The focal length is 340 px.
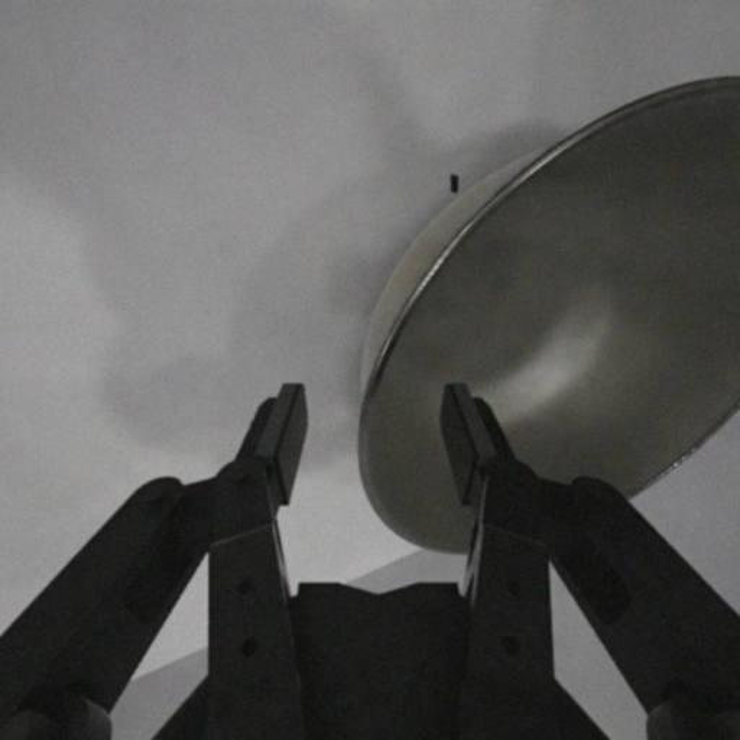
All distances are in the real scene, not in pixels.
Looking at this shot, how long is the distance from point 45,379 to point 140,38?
0.505 ft

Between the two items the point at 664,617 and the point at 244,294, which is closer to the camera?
the point at 664,617

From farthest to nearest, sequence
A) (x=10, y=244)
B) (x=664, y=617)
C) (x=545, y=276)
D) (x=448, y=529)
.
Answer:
(x=545, y=276) > (x=448, y=529) > (x=10, y=244) > (x=664, y=617)

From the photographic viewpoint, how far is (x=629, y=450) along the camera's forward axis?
0.216 m

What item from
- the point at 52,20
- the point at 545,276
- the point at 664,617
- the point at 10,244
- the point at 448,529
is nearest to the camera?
the point at 664,617

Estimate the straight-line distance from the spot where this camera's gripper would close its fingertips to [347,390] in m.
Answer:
0.097

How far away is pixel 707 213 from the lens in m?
0.156

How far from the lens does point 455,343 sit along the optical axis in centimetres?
22.3

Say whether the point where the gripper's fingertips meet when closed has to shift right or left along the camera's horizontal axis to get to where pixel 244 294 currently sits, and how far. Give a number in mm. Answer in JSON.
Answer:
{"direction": "left", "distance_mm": 65}

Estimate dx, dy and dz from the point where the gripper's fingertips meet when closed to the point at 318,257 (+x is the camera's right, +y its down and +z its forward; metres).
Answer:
(-0.028, -0.071, 0.047)

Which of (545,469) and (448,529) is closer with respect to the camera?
(448,529)

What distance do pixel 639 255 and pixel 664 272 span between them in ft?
0.054

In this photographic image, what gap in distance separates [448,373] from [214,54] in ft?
0.650

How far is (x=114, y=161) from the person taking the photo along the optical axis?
0.432 ft

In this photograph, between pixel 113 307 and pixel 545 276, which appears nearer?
pixel 113 307

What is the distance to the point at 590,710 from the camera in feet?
0.809

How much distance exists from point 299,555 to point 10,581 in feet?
0.652

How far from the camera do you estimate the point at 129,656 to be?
6.9 centimetres

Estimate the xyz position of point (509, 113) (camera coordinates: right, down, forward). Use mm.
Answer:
(67, -123, 160)

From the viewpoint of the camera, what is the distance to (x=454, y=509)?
20.4cm

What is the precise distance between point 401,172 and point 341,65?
46 mm

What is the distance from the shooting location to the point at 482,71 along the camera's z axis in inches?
5.85

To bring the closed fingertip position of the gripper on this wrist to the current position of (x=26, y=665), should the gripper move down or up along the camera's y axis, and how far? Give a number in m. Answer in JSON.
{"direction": "down", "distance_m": 0.033}

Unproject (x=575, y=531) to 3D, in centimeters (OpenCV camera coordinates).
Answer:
(4.9, 3.8, 8.0)

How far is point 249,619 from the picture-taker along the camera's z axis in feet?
0.178

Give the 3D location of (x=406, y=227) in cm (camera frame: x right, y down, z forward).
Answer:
(1.9, -7.5, 17.6)

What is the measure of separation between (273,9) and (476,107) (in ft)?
0.299
